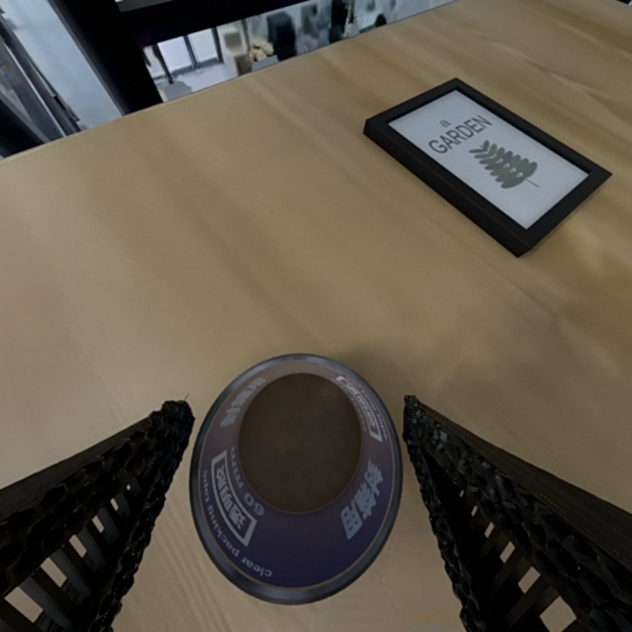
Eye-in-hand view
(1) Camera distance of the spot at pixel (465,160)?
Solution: About 22.0 centimeters
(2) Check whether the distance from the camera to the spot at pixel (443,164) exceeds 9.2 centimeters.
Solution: Yep
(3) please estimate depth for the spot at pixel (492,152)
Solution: About 22.7 centimeters
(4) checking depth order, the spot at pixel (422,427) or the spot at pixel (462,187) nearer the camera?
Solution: The spot at pixel (422,427)
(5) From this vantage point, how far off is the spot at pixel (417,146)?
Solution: About 22.5 centimeters
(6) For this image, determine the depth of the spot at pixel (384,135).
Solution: About 22.4 centimeters
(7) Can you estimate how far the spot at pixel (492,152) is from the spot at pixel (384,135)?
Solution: About 11.4 centimeters
